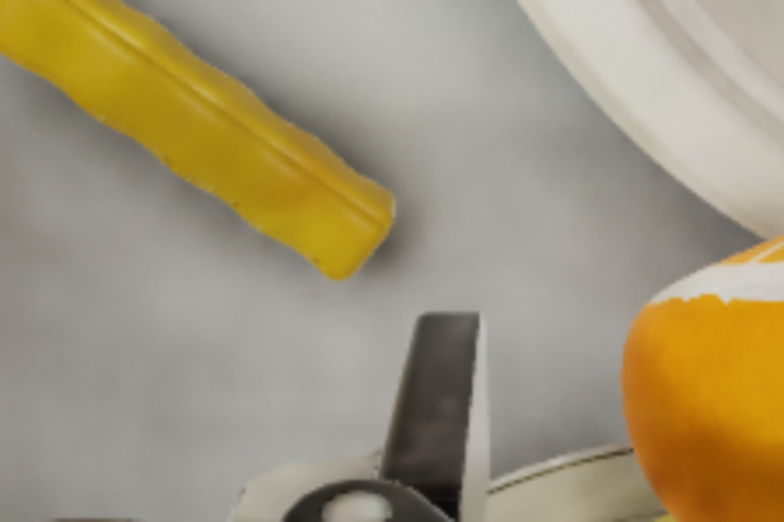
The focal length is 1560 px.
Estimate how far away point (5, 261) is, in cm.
20.8
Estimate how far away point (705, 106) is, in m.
0.18
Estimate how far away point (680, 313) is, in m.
0.16
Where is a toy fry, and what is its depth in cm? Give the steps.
Location: (260, 173)
Edges: (158, 161), (220, 72)
Apparent size = sqrt((220 - 158)^2 + (161 - 72)^2) = 108 px
True size: about 1.3 cm
Distance = focal length * true size / apparent size = 1560 * 1.3 / 108 = 18.8 cm
